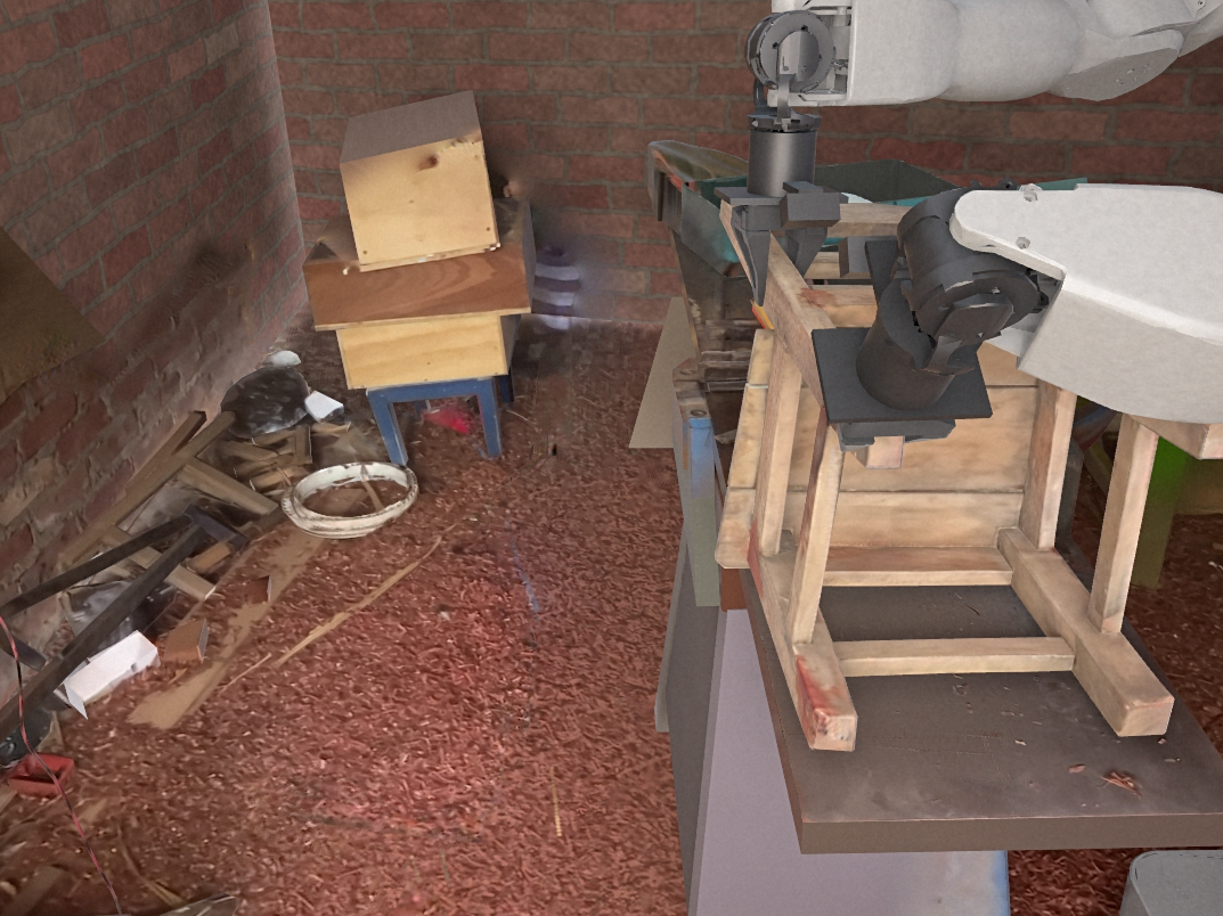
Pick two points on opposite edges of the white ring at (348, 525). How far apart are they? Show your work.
True size ≈ 28.5 cm
Edges: (295, 508), (418, 490)
Size in pixels = √((418 − 295)² + (508 − 490)²) = 124 px
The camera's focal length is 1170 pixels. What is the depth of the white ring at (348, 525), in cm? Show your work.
Depth = focal length × true size / size in pixels = 1170 × 28.5 / 124 = 268.9 cm
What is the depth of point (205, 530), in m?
2.58
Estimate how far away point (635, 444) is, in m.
2.92
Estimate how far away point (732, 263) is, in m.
1.77
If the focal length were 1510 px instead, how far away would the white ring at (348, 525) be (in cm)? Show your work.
Depth = focal length × true size / size in pixels = 1510 × 28.5 / 124 = 347.1 cm
